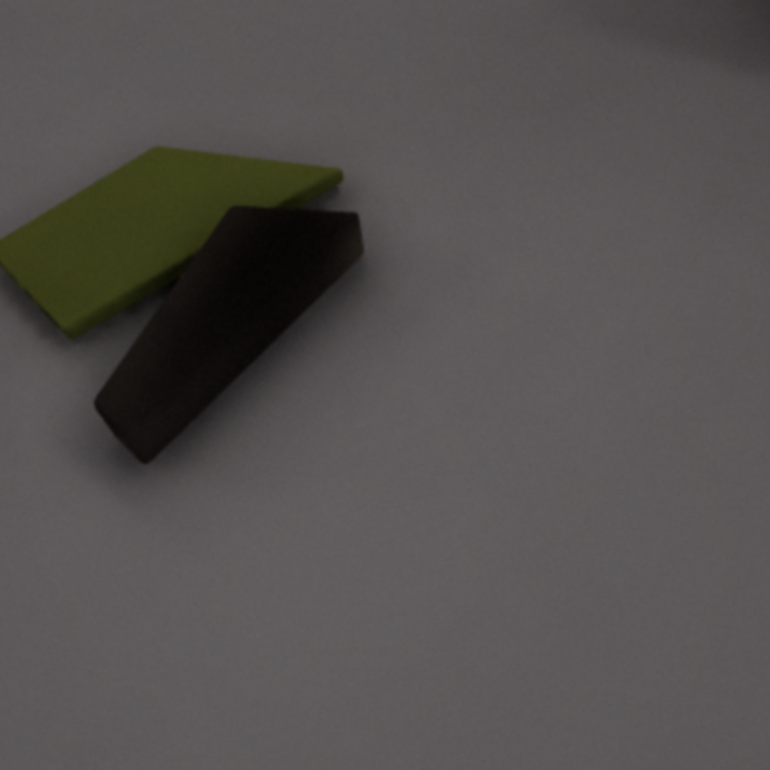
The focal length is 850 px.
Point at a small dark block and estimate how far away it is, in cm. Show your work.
Position in the image: (191, 351)
Endpoints: (106, 421), (317, 210)
Size in pixels = √((317 - 106)² + (421 - 210)²) = 298 px
Actual size ≈ 4.0 cm
Distance = focal length · actual size / size in pixels = 850 · 4.0 / 298 = 11.4 cm
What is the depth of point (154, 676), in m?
0.093
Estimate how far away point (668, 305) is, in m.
0.107
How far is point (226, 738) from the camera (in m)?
0.088
